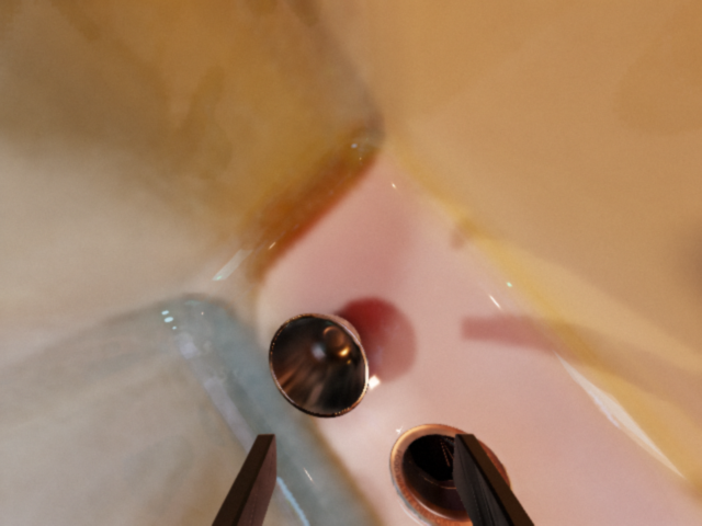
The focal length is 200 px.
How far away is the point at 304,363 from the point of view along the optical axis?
21.8cm

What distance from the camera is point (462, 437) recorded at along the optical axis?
0.263 feet

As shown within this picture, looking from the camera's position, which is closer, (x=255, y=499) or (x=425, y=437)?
(x=255, y=499)

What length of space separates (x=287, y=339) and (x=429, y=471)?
24.6 cm

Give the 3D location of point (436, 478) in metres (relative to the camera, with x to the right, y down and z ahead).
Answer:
(0.102, 0.258, 0.245)

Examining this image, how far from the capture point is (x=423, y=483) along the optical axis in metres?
0.241

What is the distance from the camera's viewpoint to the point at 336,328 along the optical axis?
22.8 centimetres

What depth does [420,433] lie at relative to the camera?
0.217 m

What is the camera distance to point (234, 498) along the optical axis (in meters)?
0.061

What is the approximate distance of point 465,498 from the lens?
76mm

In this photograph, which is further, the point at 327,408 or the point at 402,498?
the point at 402,498

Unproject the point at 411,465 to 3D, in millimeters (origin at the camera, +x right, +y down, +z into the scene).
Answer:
(74, 245, 248)

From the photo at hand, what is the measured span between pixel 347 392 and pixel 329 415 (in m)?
0.023

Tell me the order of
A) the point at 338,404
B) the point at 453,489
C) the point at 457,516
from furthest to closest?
the point at 453,489 > the point at 457,516 > the point at 338,404

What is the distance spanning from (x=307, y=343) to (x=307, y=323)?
27mm

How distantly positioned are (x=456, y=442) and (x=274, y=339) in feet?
0.495

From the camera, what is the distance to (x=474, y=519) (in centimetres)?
7.1
